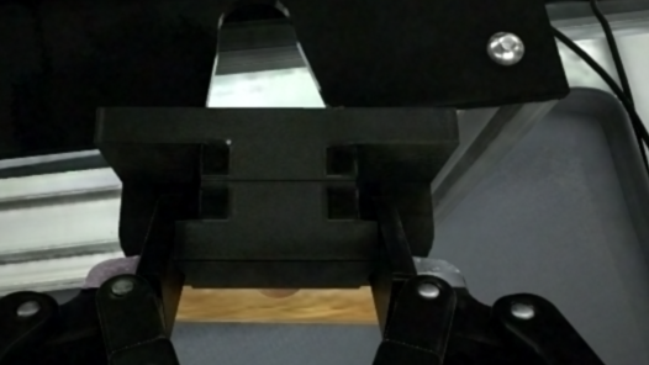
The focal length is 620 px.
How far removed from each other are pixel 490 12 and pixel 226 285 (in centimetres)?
14.5

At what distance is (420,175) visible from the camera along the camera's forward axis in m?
0.20

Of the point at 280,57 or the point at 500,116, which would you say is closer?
the point at 500,116

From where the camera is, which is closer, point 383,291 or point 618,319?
point 383,291

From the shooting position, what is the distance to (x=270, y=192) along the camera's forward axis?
164 mm

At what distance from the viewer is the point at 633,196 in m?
0.50

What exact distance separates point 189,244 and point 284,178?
1.20 inches

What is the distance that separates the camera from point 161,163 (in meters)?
0.18

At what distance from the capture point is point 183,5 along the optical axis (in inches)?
9.30

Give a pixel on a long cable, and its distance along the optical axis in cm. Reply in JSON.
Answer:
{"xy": [626, 91], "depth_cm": 53.2}

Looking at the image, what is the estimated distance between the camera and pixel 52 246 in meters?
0.43

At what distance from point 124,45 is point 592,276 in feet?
1.30

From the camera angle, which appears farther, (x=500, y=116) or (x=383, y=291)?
(x=500, y=116)

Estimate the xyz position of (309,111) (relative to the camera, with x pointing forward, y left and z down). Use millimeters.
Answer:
(172, 4, -20)

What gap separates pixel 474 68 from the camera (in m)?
0.24

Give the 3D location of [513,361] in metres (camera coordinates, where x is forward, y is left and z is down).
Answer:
(0.134, -0.040, 0.038)

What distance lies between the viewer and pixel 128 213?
0.19 meters

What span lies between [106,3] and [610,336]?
0.42 m
